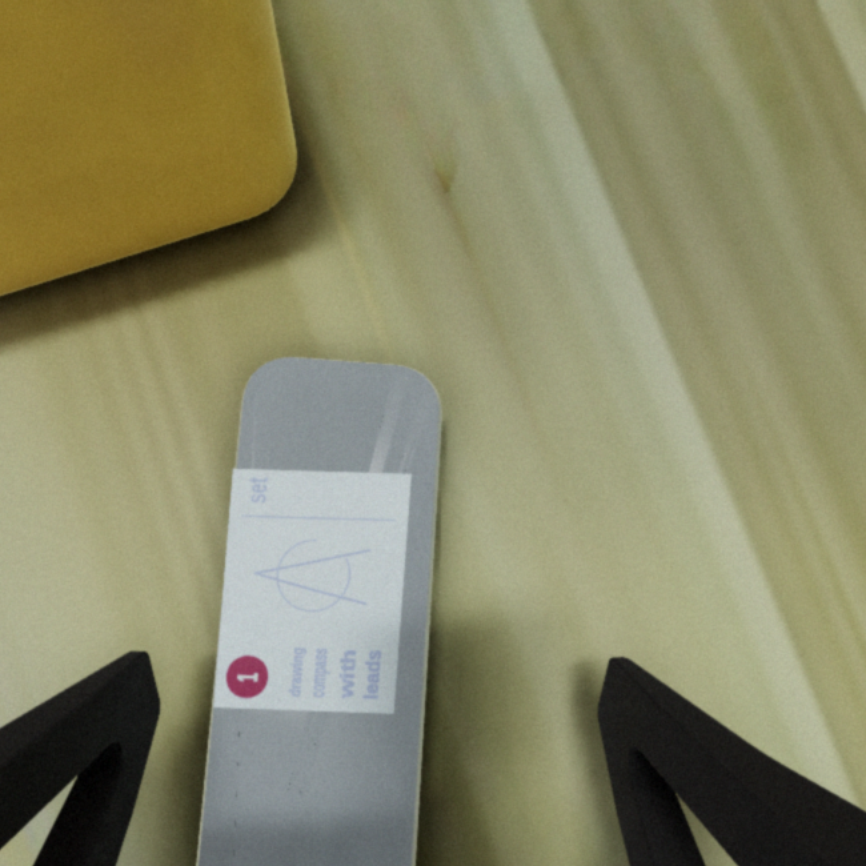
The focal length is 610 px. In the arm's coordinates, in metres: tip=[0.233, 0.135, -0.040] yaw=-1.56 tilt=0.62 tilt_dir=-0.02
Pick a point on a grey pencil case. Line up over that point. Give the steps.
Grey pencil case: pixel (351, 512)
Where the gripper would land: (380, 668)
Gap right in the picture ≈ -0.008 m
Gap up in the picture ≈ 0.032 m
Picture right, in the arm's axes = (cos(yaw), sin(yaw)) = (cos(-1.56), sin(-1.56)) = (0.011, -1.000)
Picture up, in the arm's axes = (-sin(yaw), cos(yaw)) = (1.000, 0.011)
Move = gap right × picture right + gap up × picture up = -0.008 × (0.011, -1.000) + 0.032 × (1.000, 0.011) = (0.032, 0.008) m
New position = tip + move = (0.233, 0.135) + (0.032, 0.008) = (0.265, 0.143) m
Distance to move = √(0.032² + 0.008²) = 0.033 m
Lined up before the move (within 0.02 m)? 0.033 ≥ 0.02, so no
